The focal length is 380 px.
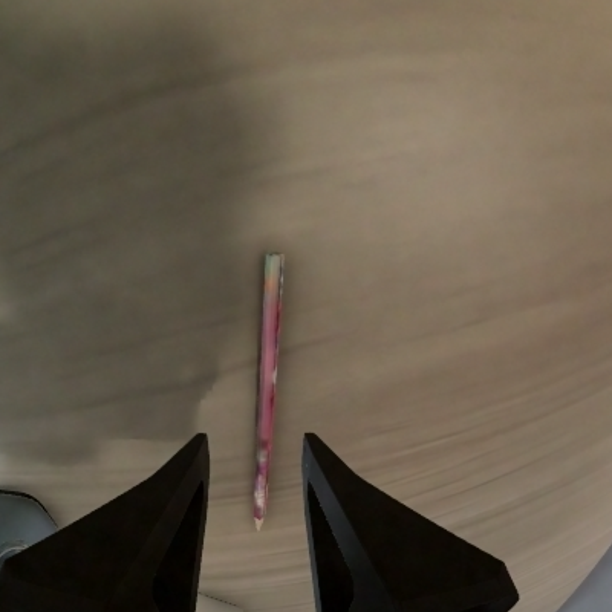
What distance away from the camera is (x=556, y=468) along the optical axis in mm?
251

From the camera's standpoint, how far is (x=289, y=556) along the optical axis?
0.242 meters

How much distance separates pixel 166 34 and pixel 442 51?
0.393ft

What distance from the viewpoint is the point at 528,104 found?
14.7 centimetres

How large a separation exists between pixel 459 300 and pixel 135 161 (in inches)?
6.46

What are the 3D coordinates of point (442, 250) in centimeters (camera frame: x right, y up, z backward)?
(6.5, 2.6, -16.9)

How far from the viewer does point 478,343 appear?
0.190 meters

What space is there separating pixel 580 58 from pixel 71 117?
0.263m

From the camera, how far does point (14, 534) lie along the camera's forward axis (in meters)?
0.157

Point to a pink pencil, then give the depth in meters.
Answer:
(273, 314), 0.161 meters

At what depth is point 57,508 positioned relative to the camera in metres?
0.203

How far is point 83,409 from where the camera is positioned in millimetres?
175

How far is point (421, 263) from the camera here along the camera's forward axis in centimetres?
17.0

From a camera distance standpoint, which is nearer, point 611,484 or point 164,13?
point 164,13

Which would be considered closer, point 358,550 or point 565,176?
point 358,550

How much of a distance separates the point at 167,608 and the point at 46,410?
0.516 feet

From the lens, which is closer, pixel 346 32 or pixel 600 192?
pixel 346 32

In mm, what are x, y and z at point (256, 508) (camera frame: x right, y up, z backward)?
(-28, -125, -207)
